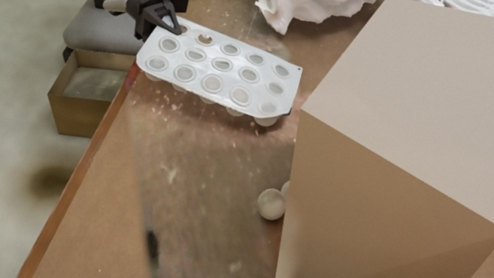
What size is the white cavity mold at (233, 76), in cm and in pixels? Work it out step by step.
Actual span ~ 31.0 cm
Opposite edges: (145, 42), (293, 100)
Span in pixels = sqrt((293 - 145)**2 + (100 - 42)**2) = 159 px
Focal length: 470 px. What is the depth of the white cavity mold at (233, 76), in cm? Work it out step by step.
Depth = focal length * actual span / span in pixels = 470 * 31.0 / 159 = 91.6 cm
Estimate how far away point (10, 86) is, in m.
1.681
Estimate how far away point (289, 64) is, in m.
0.978
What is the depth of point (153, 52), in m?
0.917
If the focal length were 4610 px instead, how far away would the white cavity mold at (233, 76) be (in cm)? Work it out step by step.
Depth = focal length * actual span / span in pixels = 4610 * 31.0 / 159 = 898.8 cm
